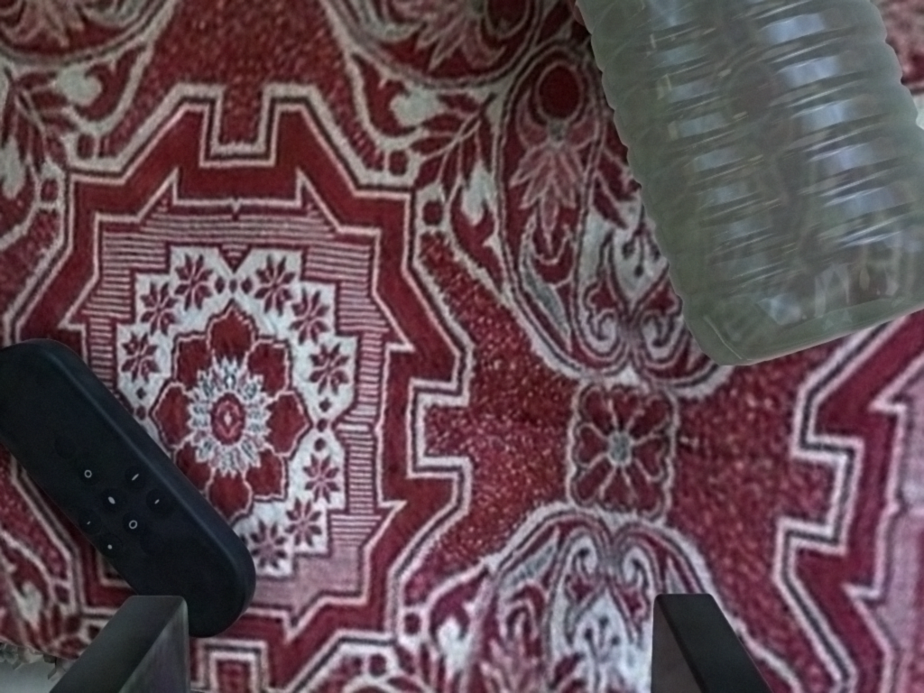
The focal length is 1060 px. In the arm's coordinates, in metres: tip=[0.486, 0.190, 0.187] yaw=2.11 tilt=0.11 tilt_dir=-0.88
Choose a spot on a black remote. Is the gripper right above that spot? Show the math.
Black remote: at (68, 458)
Where the gripper would land: (510, 375)
Gap right in the picture: about -0.136 m
Gap up in the picture: about -0.026 m
Picture right, in the arm's axes = (cos(yaw), sin(yaw)) = (cos(2.11), sin(2.11)) = (-0.513, 0.858)
Picture up, in the arm's axes = (-sin(yaw), cos(yaw)) = (-0.858, -0.513)
Move = gap right * picture right + gap up * picture up = -0.136 * (-0.513, 0.858) + (-0.026) * (-0.858, -0.513) = (0.092, -0.103) m
New position = tip + move = (0.486, 0.190) + (0.092, -0.103) = (0.578, 0.087) m
Distance to move = sqrt(0.092^2 + (-0.103)^2) = 0.138 m
Lined up (within 0.02 m)? 0.138 >= 0.02, so no
